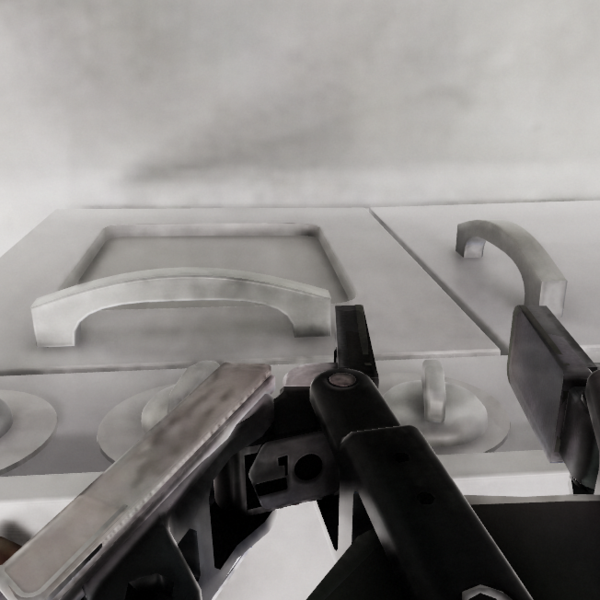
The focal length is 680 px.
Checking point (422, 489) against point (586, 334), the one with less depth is point (422, 489).
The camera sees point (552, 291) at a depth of 30.4 cm.
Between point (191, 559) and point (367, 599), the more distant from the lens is point (191, 559).
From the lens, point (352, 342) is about 14.5 cm away.
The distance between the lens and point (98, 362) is 26.4 cm.
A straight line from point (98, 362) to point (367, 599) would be 20.3 cm long.
